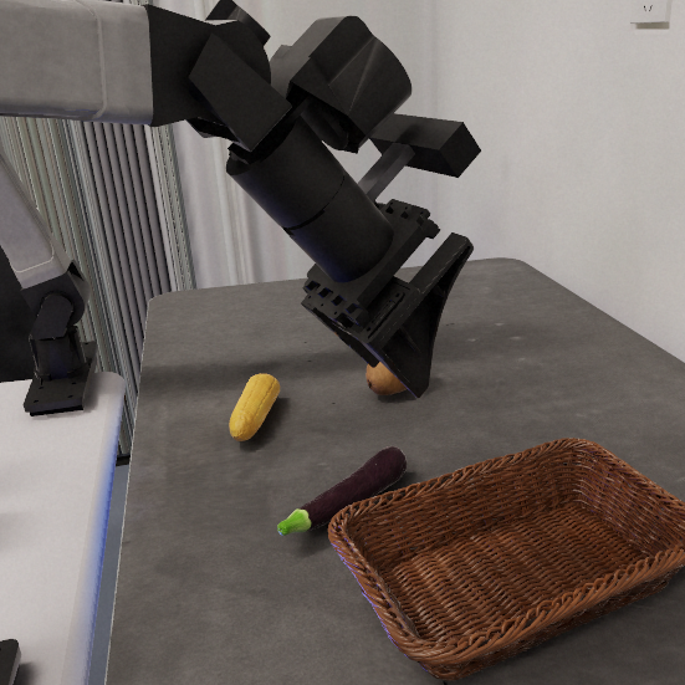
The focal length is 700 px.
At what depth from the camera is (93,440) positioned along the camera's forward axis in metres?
0.88

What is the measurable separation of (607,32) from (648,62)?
125 mm

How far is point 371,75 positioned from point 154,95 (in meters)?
0.13

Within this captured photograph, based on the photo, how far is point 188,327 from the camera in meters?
1.21

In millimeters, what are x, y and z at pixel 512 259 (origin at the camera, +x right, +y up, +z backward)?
(372, 180, -1481)

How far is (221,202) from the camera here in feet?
6.23

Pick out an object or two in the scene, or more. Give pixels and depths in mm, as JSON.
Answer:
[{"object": "yellow corn cob", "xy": [240, 420], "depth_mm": 831}, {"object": "brown woven basket", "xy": [550, 588], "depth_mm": 565}, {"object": "dark purple eggplant", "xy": [384, 469], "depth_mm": 715}]

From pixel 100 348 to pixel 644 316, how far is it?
5.152 ft

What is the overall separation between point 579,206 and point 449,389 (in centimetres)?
49.4

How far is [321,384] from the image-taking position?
0.98 m

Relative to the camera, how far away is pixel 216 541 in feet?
2.25

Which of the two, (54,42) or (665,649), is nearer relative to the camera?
(54,42)

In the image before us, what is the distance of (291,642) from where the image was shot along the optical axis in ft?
1.84

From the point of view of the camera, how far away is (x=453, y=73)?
1.74 metres

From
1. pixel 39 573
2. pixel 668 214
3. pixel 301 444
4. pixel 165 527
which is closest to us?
pixel 39 573

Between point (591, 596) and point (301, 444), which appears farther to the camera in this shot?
point (301, 444)

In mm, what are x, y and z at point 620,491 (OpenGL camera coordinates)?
(263, -141, -628)

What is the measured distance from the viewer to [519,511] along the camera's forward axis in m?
0.66
